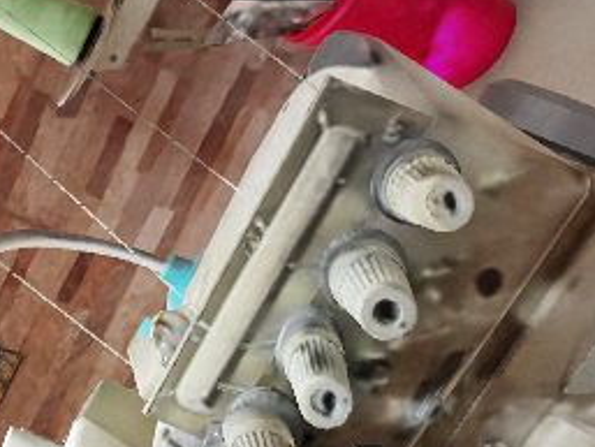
Tell me which of point column 577, row 119 and point column 415, row 130 is more distant from the lens.
a. point column 415, row 130
b. point column 577, row 119
-> b.
depth from camera for point column 371, row 163
a. 43 cm
b. 6 cm
c. 22 cm
d. 12 cm
-> c.
Which of point column 172, row 332 and point column 413, row 116 is at the front, depth-wise?
a. point column 413, row 116
b. point column 172, row 332
-> a.
At what distance from the camera does point column 519, row 350 appear?
a. 49 cm
b. 25 cm
-> b.
I'd like the distance from the camera to point column 566, row 283.
a. 15 cm
b. 25 cm
-> b.
Judging from the image, how far is point column 371, row 163 from point column 519, row 350?
a. 16 cm
b. 4 cm
c. 2 cm
d. 8 cm
-> d.
Using depth, how far is point column 566, row 283 from point column 413, row 116?
a. 33 cm
b. 69 cm
c. 16 cm
d. 8 cm
-> d.
